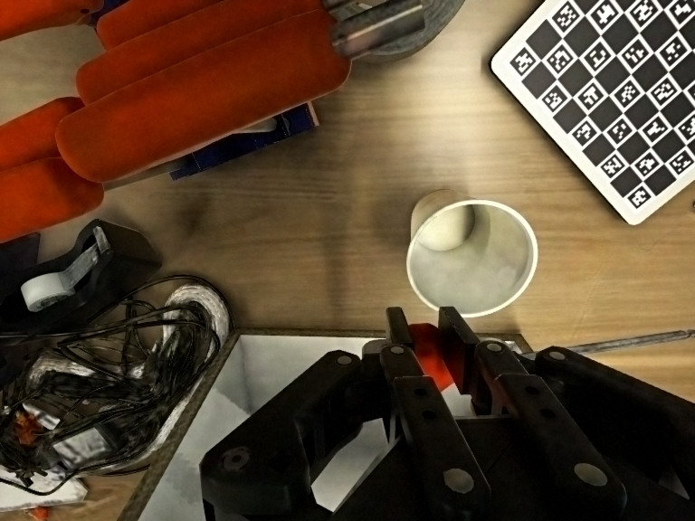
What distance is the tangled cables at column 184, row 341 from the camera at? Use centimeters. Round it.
41 cm
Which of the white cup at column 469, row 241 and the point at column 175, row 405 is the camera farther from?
the point at column 175, row 405
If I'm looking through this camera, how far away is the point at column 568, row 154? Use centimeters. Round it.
32 cm
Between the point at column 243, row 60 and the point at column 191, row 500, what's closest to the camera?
the point at column 243, row 60
